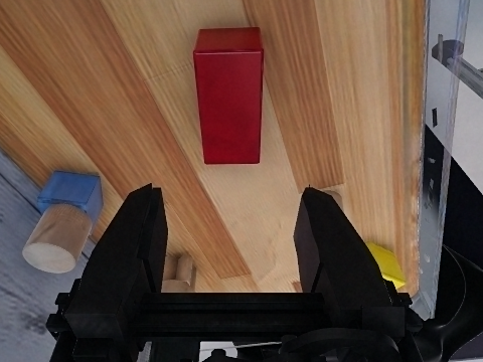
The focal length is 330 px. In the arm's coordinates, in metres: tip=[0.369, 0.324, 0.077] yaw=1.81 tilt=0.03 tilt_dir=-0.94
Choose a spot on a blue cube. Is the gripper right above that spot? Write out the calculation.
Blue cube: pixel (91, 193)
Going straight down, the gripper lands at: (232, 136)
Error right in the image ≈ -0.088 m
Error up in the image ≈ -0.053 m
Image right, in the arm's axes = (cos(yaw), sin(yaw)) = (cos(1.81), sin(1.81)) = (-0.237, 0.972)
Image up, in the arm's axes = (-sin(yaw), cos(yaw)) = (-0.972, -0.237)
Move = error right × image right + error up × image up = -0.088 × (-0.237, 0.972) + (-0.053) × (-0.972, -0.237) = (0.072, -0.073) m
Goal = tip + move = (0.369, 0.324) + (0.072, -0.073) = (0.441, 0.251) m
Distance to move = √(0.072² + (-0.073)²) = 0.103 m
Lined up (within 0.02 m)? 0.103 ≥ 0.02, so no
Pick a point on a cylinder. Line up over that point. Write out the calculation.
Cylinder: pixel (56, 227)
Going straight down, the gripper lands at: (232, 136)
Error right in the image ≈ -0.097 m
Error up in the image ≈ -0.051 m
Image right, in the arm's axes = (cos(yaw), sin(yaw)) = (cos(1.81), sin(1.81)) = (-0.237, 0.972)
Image up, in the arm's axes = (-sin(yaw), cos(yaw)) = (-0.972, -0.237)
Move = error right × image right + error up × image up = -0.097 × (-0.237, 0.972) + (-0.051) × (-0.972, -0.237) = (0.073, -0.082) m
Goal = tip + move = (0.369, 0.324) + (0.073, -0.082) = (0.442, 0.242) m
Distance to move = √(0.073² + (-0.082)²) = 0.110 m
Already lined up (within 0.02 m)? 0.110 ≥ 0.02, so no
